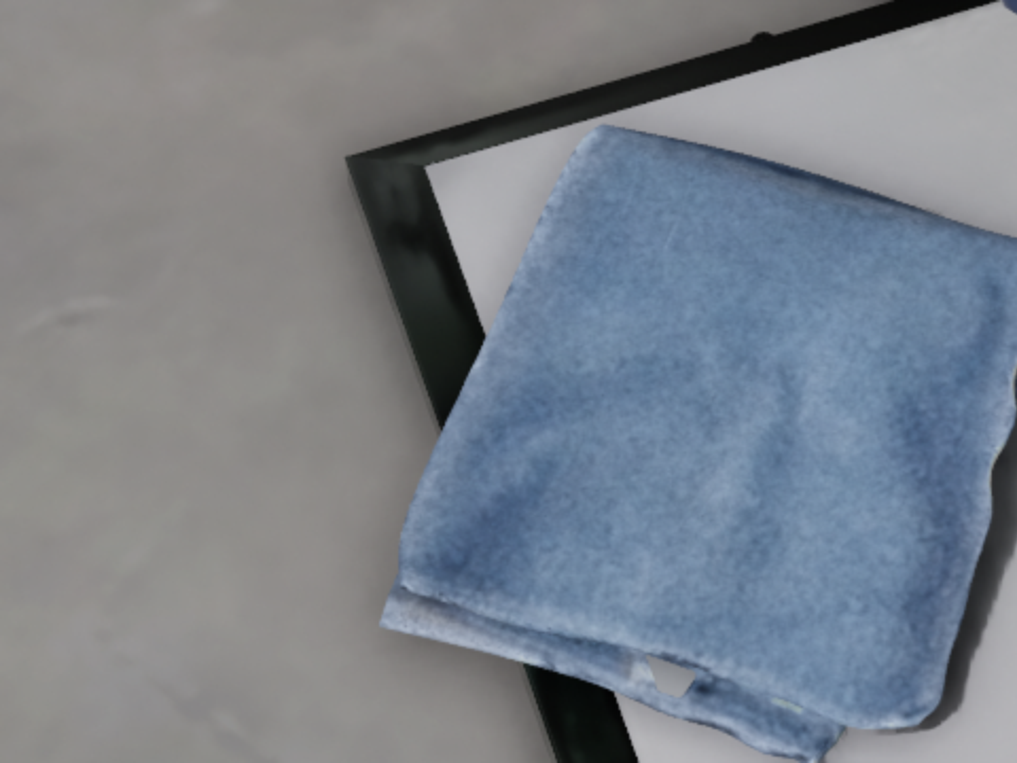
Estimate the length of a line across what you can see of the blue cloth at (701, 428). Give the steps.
Real span ≈ 14.5 cm
Endpoints: (479, 355), (989, 524)
Span in pixels = √((989 − 479)² + (524 − 355)²) = 537 px
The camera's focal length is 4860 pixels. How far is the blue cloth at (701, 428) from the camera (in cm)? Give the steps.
Depth = focal length × real span ÷ span in pixels = 4860 × 14.5 ÷ 537 = 131.2 cm
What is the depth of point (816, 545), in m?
1.273
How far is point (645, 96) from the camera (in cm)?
135.5
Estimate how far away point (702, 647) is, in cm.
126.3
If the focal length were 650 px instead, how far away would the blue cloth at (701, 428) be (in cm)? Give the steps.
Depth = focal length × real span ÷ span in pixels = 650 × 14.5 ÷ 537 = 17.6 cm
